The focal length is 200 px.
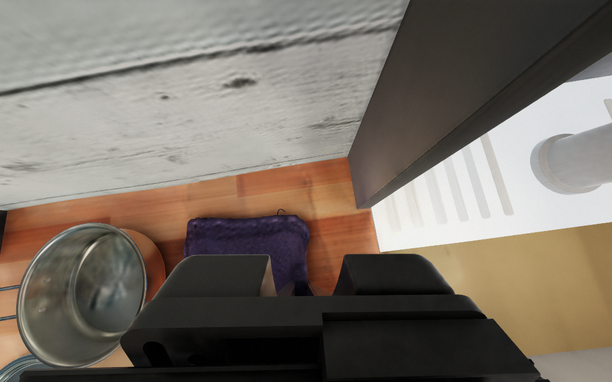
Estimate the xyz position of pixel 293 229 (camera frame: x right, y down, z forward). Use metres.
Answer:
(-0.010, 0.030, 0.158)

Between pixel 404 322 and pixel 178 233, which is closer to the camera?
pixel 404 322

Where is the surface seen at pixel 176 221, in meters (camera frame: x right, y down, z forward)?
(-0.114, 0.027, 0.176)

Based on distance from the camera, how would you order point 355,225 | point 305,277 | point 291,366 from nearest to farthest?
point 291,366 → point 305,277 → point 355,225

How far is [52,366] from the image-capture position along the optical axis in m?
0.134

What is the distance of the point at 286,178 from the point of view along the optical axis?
177 mm

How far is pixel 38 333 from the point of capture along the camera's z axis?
14.3 cm

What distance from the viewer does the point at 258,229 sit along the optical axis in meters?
0.160

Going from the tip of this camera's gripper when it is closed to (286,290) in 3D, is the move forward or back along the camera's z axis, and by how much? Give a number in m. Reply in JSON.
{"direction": "back", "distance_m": 0.040}

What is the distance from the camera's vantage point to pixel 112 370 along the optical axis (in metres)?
0.031

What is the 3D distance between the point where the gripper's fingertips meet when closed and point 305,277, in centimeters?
1.2

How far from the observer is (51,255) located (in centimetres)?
15.5

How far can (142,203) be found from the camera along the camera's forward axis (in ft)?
0.594

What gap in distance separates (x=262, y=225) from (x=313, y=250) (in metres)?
0.046

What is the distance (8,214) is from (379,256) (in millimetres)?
326

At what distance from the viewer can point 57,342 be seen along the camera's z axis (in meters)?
0.146

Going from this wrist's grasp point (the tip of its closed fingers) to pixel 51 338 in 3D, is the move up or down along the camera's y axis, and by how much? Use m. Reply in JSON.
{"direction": "down", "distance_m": 0.038}

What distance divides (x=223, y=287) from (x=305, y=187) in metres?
0.139

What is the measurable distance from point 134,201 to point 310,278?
17.1cm

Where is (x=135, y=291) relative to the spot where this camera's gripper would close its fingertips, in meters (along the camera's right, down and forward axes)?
(-0.136, 0.014, 0.019)

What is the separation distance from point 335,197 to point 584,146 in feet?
0.561

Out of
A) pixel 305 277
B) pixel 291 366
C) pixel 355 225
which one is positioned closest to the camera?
pixel 291 366

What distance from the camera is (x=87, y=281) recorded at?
17.0 centimetres

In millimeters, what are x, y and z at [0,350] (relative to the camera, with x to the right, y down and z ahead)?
(-251, 131, 166)

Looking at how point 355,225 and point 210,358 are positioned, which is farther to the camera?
point 355,225

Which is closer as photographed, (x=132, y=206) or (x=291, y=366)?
(x=291, y=366)

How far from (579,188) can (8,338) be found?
0.472 m
